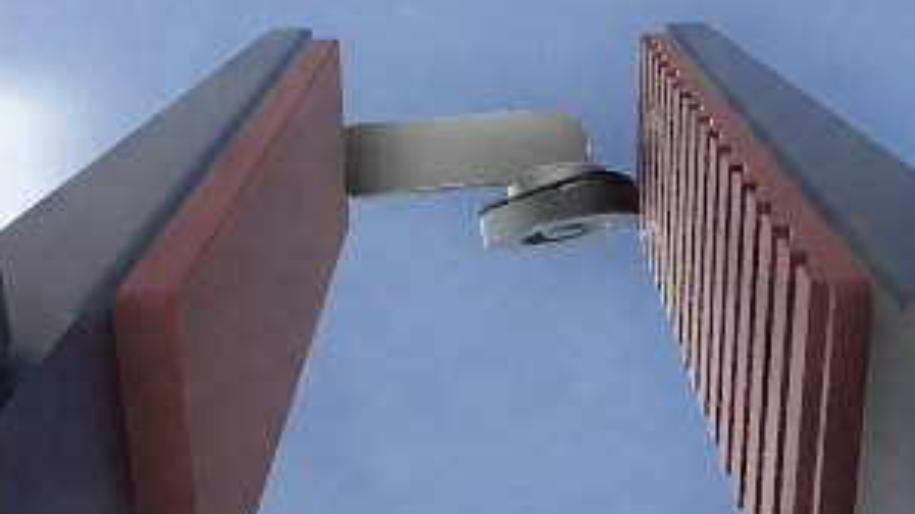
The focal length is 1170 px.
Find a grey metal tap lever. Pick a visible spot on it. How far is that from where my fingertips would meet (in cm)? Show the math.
Where the fingertips would meet: pixel (490, 136), depth ≈ 12.5 cm
Grey metal tap lever: pixel (552, 178), depth ≈ 11.9 cm
Forward = object depth − fingertip depth = 11.9 − 12.5 = -0.6 cm
Right of the fingertips ≈ 0.6 cm
Down from the fingertips ≈ 0.5 cm
Total distance = √(forward² + right² + down²) = √((-0.6)² + 0.6² + 0.5²) = 1.0 cm
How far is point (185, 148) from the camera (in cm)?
7.9
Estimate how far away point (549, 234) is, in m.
0.12
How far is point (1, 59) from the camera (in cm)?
23.1
